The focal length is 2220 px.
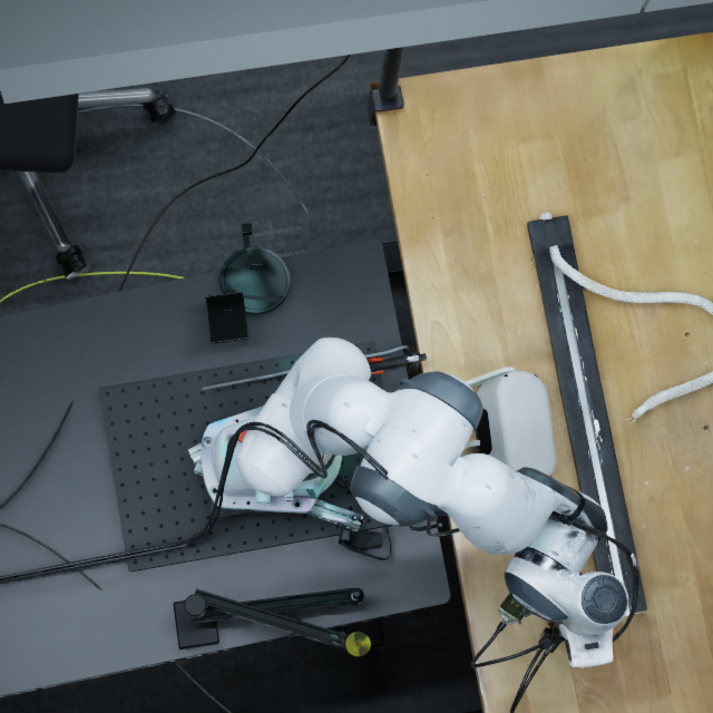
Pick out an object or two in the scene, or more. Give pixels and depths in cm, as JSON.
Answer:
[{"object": "white rope", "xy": [677, 296], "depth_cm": 369.9}, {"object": "black channel bar", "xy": [584, 389], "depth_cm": 366.8}]

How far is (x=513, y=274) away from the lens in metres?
3.710

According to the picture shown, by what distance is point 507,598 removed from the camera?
3335 mm

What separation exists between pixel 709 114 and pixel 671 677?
96.0cm

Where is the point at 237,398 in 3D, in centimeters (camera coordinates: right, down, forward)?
(-19.3, 6.8, 361.9)

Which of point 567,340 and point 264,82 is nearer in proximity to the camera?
point 567,340

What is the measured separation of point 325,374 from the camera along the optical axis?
10.253ft

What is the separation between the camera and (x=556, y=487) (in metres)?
3.089

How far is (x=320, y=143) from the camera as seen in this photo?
4515 mm

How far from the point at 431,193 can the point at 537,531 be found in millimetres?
868

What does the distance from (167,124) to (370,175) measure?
0.424 metres

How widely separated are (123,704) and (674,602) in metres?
1.184

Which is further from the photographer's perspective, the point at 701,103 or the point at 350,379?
the point at 701,103

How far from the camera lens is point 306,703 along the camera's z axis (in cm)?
425.9

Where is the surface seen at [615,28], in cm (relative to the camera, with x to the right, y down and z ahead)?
(53.7, -68.0, 460.5)

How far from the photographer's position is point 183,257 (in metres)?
4.445

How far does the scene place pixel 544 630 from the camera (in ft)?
11.321
